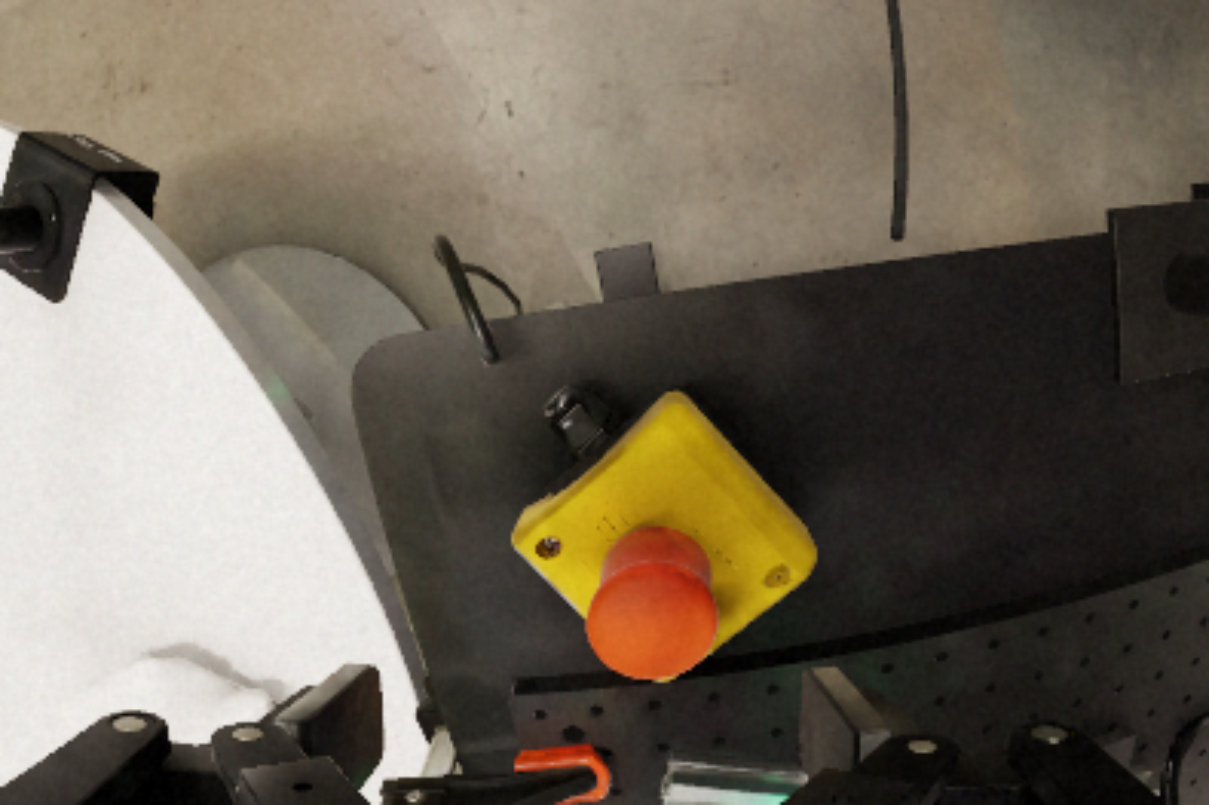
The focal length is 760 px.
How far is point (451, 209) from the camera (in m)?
1.050
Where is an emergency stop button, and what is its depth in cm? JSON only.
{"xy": [674, 561], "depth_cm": 20.7}
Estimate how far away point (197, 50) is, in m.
1.012
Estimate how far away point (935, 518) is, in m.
0.294
